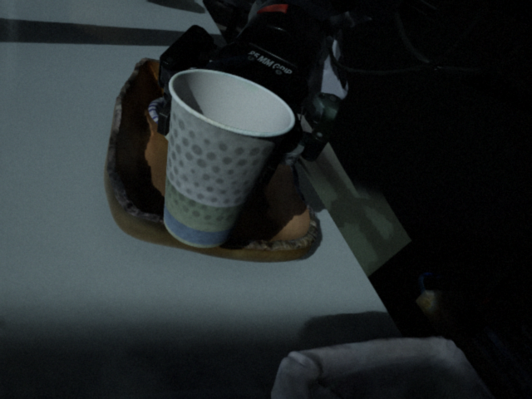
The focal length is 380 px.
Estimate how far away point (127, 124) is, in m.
0.518
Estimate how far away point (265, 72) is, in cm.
31.6
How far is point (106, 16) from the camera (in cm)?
97.1
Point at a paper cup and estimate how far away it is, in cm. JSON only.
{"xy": [212, 161], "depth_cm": 24.3}
